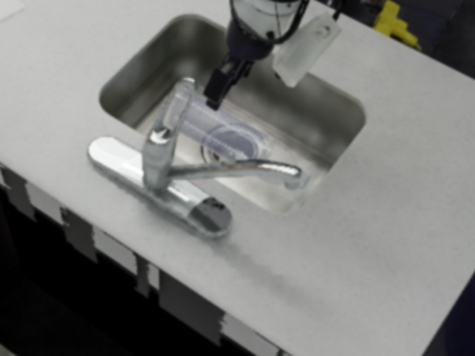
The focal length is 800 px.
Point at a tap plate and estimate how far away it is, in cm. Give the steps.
Location: (210, 215)
Endpoints: (91, 141), (229, 229)
Size in pixels = sqrt((229 - 91)^2 + (229 - 141)^2) = 164 px
True size: about 25.6 cm
Distance from the camera = focal length * true size / size in pixels = 800 * 25.6 / 164 = 124.9 cm
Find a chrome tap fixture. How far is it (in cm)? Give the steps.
Location: (159, 163)
Endpoints: (151, 173), (182, 78)
Size in pixels = sqrt((182 - 151)^2 + (173 - 78)^2) = 100 px
True size: about 13.9 cm
Distance from the camera = focal length * true size / size in pixels = 800 * 13.9 / 100 = 111.2 cm
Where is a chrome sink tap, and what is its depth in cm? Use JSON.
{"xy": [157, 181], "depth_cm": 114.9}
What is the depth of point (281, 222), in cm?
116.6
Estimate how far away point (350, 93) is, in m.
1.29
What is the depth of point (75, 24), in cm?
136.6
